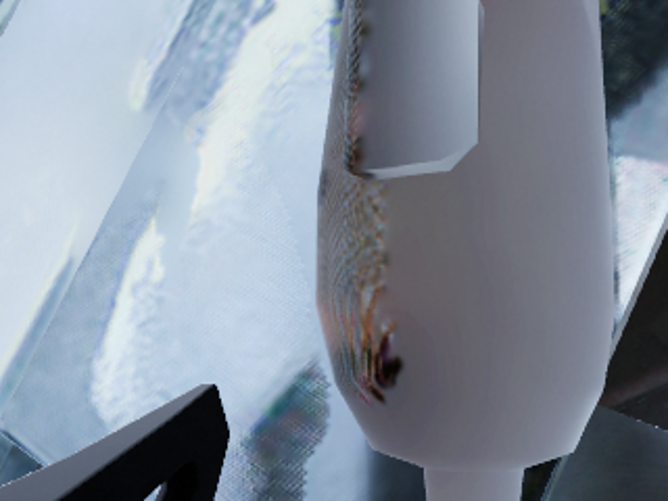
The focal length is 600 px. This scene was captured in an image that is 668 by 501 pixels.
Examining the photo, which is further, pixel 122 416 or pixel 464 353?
pixel 122 416

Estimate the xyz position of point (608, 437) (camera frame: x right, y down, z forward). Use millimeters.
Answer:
(78, 53, 155)

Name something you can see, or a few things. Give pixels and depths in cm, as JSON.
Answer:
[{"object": "red bar", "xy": [666, 376], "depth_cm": 76.0}]

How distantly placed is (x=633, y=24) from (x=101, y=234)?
0.671 ft

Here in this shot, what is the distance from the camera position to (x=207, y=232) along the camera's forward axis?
228 mm

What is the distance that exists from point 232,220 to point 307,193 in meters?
0.031

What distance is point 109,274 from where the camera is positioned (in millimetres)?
246

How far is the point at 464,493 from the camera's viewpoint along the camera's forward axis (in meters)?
0.117

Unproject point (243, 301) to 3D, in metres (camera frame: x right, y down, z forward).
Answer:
(-0.030, 0.018, 0.211)

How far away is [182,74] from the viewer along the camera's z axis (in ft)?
0.843

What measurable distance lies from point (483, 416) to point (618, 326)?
6.7 cm

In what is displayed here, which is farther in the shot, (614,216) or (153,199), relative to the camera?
(153,199)

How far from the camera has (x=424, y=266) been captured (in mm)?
104

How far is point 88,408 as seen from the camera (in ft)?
0.760

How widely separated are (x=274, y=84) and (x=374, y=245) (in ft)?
0.454

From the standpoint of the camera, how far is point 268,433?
192 mm

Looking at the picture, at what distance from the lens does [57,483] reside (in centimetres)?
8.0

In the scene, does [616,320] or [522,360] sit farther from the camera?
[616,320]
